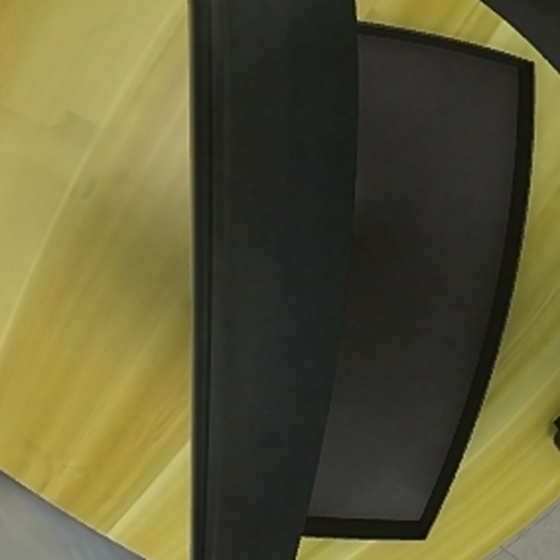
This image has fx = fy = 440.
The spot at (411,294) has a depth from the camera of 9.5 inches.
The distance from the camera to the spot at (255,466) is 2.7 inches.
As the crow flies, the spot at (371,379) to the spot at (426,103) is 6.2 inches.
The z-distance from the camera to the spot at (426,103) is 8.4 inches.
